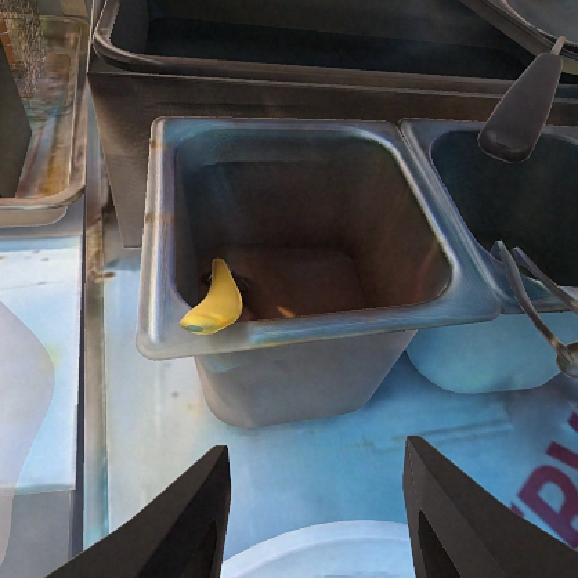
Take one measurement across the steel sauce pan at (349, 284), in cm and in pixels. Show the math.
True size ≈ 16.1 cm
Opposite edges: (141, 270), (486, 278)
Size in the image = √((486 − 141)² + (278 − 270)²) = 345 px
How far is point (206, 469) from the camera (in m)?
0.084
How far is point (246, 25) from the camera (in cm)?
53.9
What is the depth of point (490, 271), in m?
0.230
